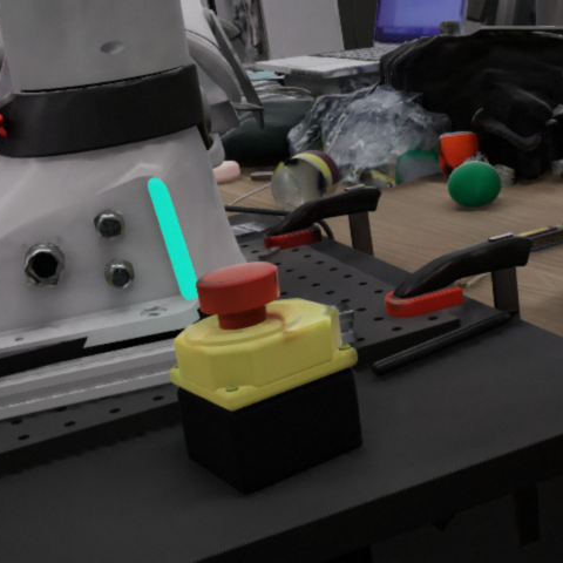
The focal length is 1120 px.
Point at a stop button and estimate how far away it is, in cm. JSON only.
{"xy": [265, 433], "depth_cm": 52.1}
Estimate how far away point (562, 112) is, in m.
1.30
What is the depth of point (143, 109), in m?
0.65
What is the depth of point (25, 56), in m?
0.65
